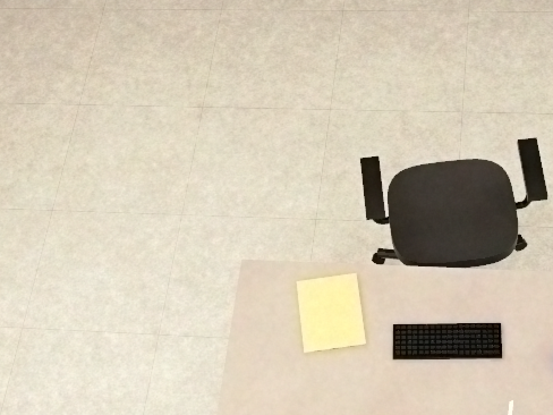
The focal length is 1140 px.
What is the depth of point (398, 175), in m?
4.43
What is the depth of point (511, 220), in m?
4.28
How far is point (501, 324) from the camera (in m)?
3.81
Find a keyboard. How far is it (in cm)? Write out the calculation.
Position in the image: (471, 336)
Opposite edges: (393, 341), (502, 341)
Apparent span = 502 − 393 = 109 px
Physical span ≈ 35.8 cm
Distance = focal length × physical span / apparent span = 1140 × 35.8 / 109 = 374.4 cm
